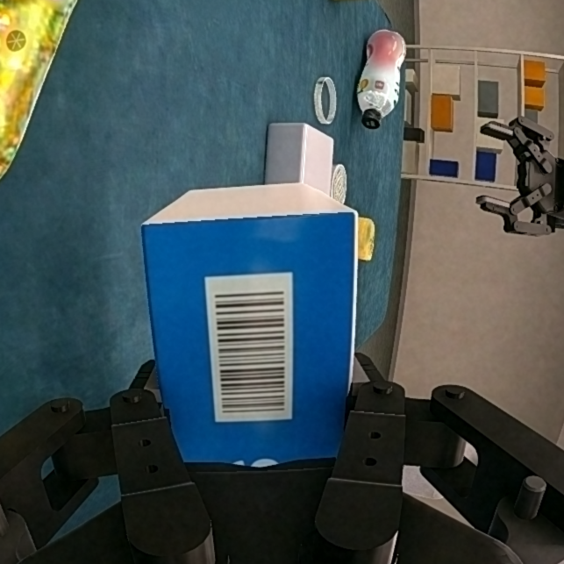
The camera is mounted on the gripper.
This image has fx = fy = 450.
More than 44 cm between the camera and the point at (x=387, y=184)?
Yes
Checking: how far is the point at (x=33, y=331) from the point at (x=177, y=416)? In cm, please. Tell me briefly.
About 13.7 cm apart.
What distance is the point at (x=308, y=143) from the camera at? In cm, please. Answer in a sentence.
It's about 40.5 cm away.
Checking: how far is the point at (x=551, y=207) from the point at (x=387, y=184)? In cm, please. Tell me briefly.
Best guess: 50.9 cm.
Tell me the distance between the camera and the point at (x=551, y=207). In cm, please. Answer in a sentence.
It's about 48.4 cm away.
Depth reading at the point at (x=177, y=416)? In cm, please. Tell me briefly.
11.7 cm.
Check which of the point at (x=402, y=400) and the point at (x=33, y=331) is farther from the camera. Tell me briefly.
The point at (x=33, y=331), by depth.
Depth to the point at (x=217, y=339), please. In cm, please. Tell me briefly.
Roughly 11.2 cm from the viewpoint.
